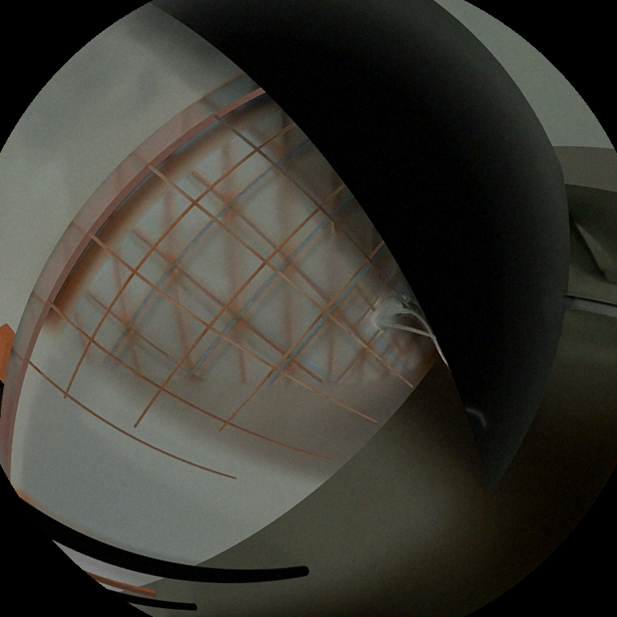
How far back from the lens is the grey strip @ (575, 300)? No need to be exact.
30 cm
How much further from the lens than the point at (138, 170) is the point at (120, 362)? No need to be exact.
4 cm
between the point at (80, 359) and the point at (374, 317) which is further from camera
the point at (374, 317)
Where along the depth axis is the point at (140, 177), counting from the camera? No need to be exact.
19 cm
